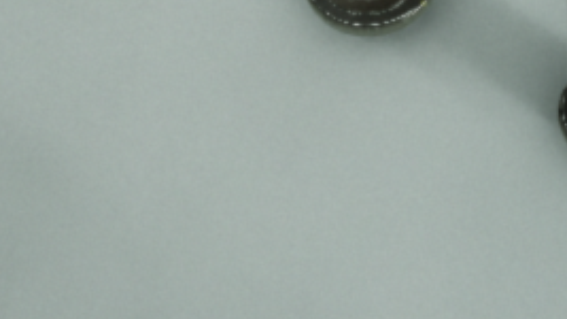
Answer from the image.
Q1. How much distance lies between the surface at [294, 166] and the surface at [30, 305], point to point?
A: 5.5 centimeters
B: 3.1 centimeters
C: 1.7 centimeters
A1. A: 5.5 centimeters

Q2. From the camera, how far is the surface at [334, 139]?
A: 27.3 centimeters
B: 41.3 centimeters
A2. A: 27.3 centimeters

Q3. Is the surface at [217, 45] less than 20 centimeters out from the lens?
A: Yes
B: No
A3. B: No

